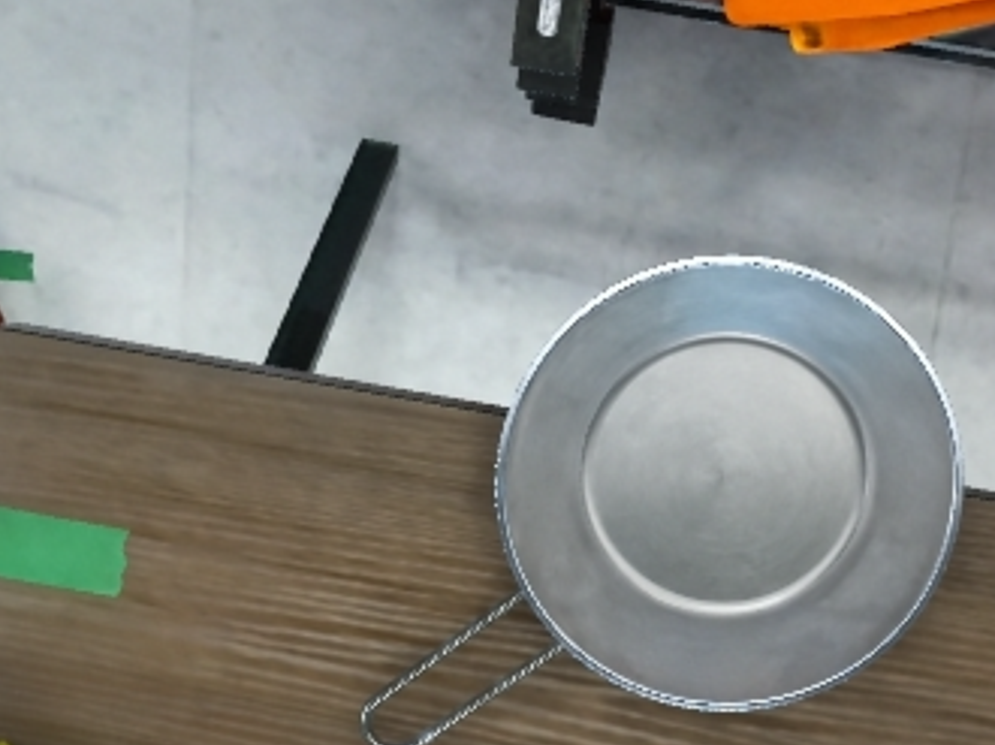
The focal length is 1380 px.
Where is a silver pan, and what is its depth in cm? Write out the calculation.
Pixel: (743, 466)
Opposite edges: (620, 284), (676, 705)
Apparent span = sqrt((676 - 620)^2 + (705 - 284)^2) = 425 px
Physical span ≈ 12.8 cm
Distance = focal length * physical span / apparent span = 1380 * 12.8 / 425 = 41.6 cm
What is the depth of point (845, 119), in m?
1.067
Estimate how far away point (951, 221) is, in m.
1.078
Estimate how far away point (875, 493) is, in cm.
42.5
